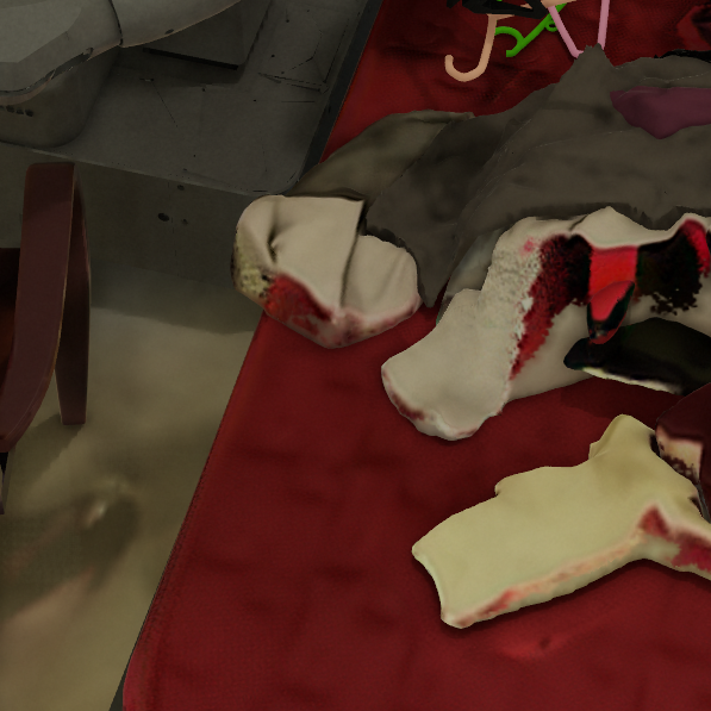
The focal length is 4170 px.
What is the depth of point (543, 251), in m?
4.410
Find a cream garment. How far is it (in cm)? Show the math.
Position in the image: (644, 515)
Edges: (419, 540), (699, 497)
Apparent span = √((699 - 419)² + (540 - 497)²) = 283 px
Real span ≈ 29.0 cm
Depth = focal length · real span / apparent span = 4170 · 29.0 / 283 = 427.3 cm
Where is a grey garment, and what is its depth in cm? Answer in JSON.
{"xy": [566, 137], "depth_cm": 452.2}
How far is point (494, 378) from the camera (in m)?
4.434
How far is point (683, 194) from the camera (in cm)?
443.0
